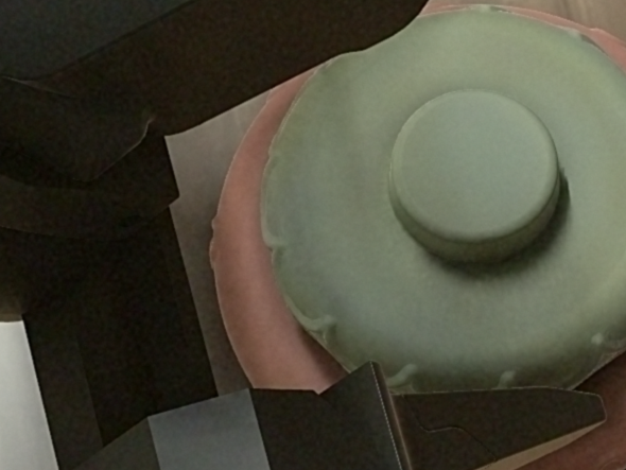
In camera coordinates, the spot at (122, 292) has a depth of 16 inches.
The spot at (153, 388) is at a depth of 16 inches.
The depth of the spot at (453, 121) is 19 inches.
